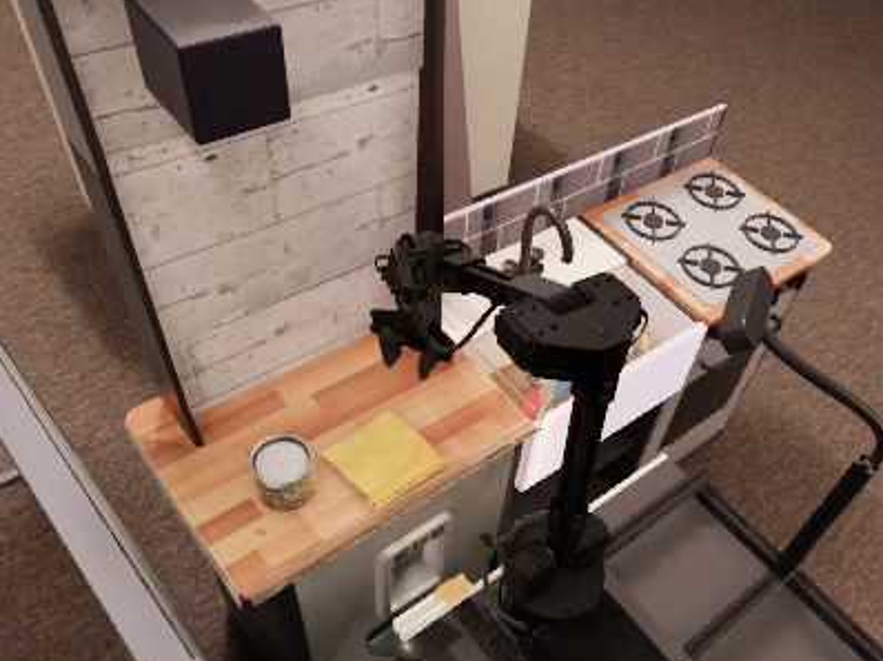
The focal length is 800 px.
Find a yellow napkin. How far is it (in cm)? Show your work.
Pixel: (387, 475)
Endpoints: (350, 481), (419, 434)
Span in the image = √((419 - 350)² + (481 - 434)²) = 83 px
Physical span ≈ 9.8 cm
Depth = focal length × physical span / span in the image = 800 × 9.8 / 83 = 94.5 cm
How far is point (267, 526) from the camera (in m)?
0.858
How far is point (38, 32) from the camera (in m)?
0.576
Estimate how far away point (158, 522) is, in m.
1.415
